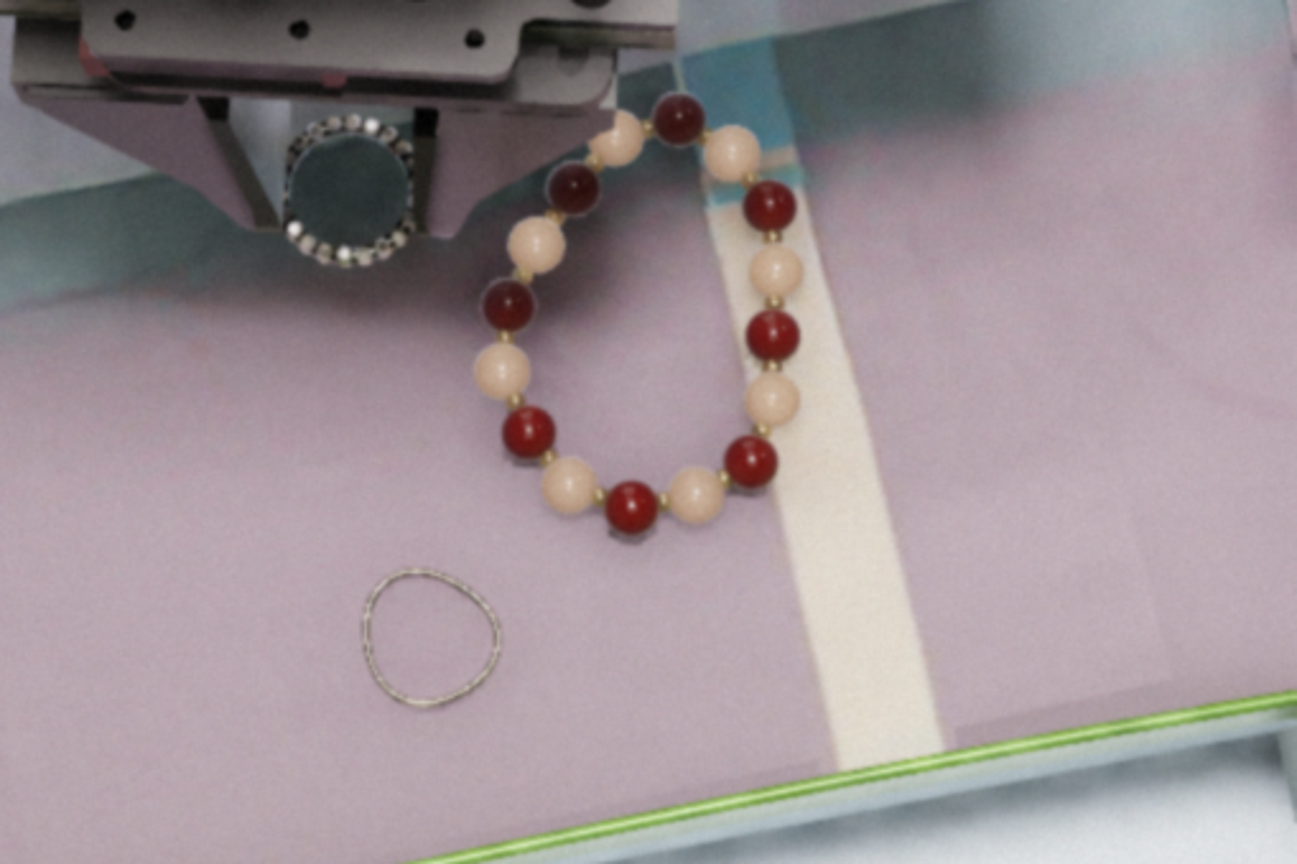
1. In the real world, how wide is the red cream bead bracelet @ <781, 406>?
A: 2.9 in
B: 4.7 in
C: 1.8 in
C: 1.8 in
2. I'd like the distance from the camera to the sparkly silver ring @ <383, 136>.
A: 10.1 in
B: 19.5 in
B: 19.5 in
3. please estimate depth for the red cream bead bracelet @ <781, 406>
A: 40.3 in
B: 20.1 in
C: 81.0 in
B: 20.1 in
